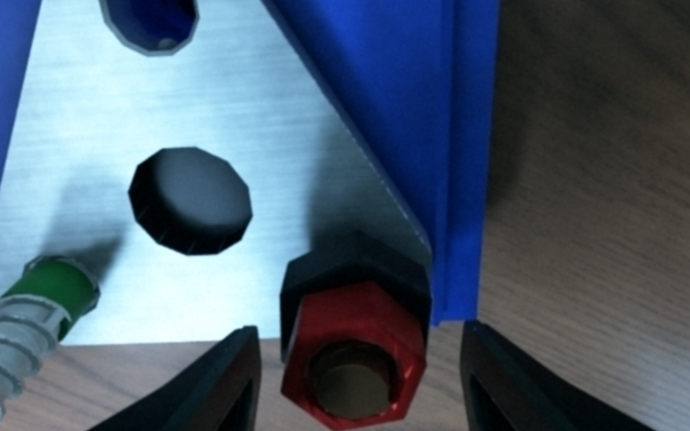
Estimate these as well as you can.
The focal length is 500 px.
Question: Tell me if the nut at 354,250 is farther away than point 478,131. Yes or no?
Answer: no

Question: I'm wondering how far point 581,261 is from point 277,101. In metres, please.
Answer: 0.172

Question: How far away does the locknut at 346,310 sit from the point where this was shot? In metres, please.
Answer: 0.111

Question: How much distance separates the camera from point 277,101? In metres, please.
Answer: 0.128

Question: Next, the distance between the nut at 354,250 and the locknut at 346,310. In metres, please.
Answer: 0.017

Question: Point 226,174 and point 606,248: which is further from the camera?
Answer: point 606,248

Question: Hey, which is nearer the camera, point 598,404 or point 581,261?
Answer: point 598,404

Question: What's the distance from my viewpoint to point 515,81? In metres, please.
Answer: 0.195

